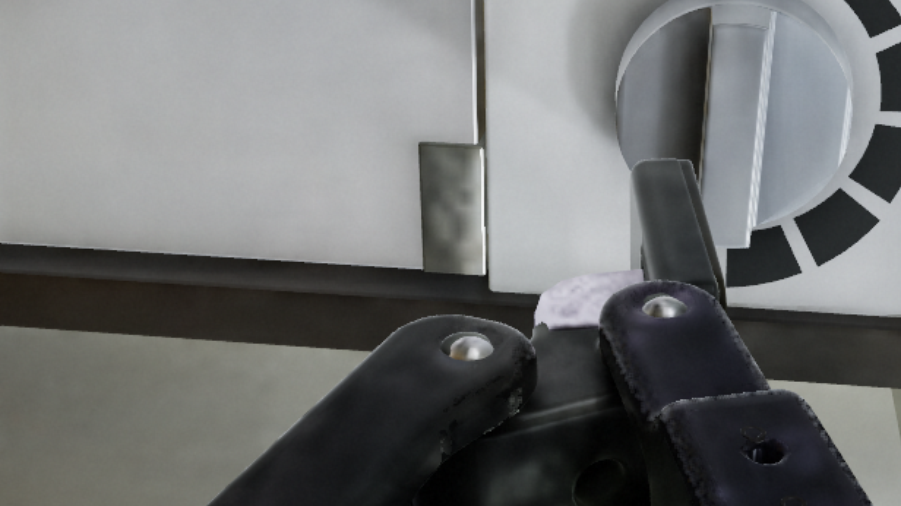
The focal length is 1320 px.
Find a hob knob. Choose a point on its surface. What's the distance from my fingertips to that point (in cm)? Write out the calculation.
Where the fingertips would meet: pixel (805, 223), depth ≈ 17.1 cm
Hob knob: pixel (759, 57), depth ≈ 20.1 cm
Ahead = object depth - fingertip depth = 20.1 - 17.1 = 3.0 cm
Right of the fingertips ≈ -0.1 cm
Down from the fingertips ≈ -2.5 cm
Total distance = sqrt(ahead^2 + right^2 + down^2) = sqrt(3.0^2 + (-0.1)^2 + (-2.5)^2) = 3.9 cm
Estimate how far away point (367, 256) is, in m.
0.250
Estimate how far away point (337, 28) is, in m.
0.233
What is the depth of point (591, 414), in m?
0.121
